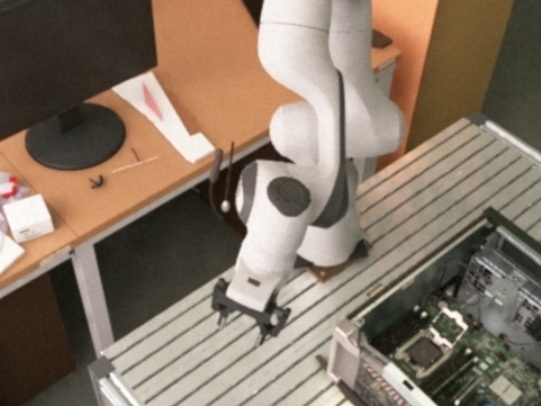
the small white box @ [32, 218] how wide 9 centimetres.
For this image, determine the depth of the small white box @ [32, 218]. 183 centimetres.
